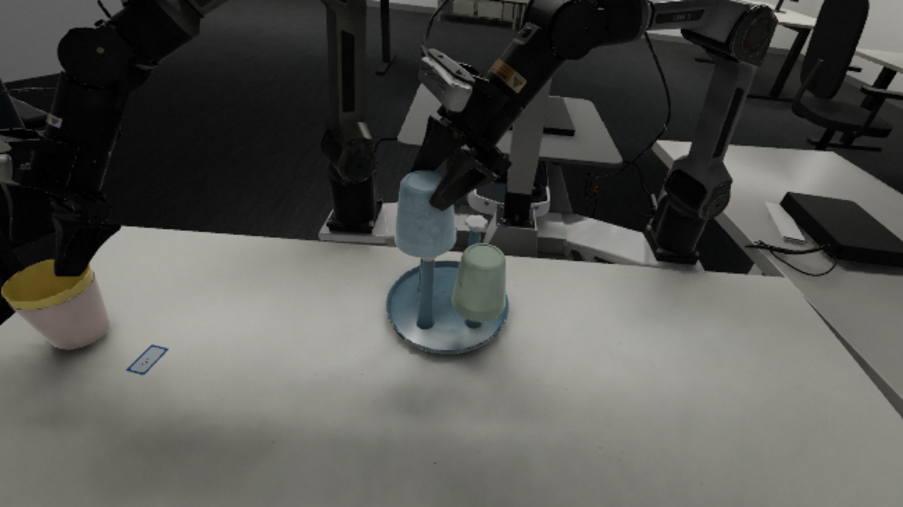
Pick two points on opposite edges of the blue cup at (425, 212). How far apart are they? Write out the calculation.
Physical size ≈ 10.1 cm
Opposite edges: (425, 170), (425, 258)
Size in the image = 258 - 170 = 88 px
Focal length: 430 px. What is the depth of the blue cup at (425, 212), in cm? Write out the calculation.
Depth = focal length × physical size / size in the image = 430 × 10.1 / 88 = 49.4 cm
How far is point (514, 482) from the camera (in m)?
0.46
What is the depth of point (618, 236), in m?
0.89
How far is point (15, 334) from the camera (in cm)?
54.1
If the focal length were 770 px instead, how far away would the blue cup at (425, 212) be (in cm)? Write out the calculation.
Depth = focal length × physical size / size in the image = 770 × 10.1 / 88 = 88.4 cm
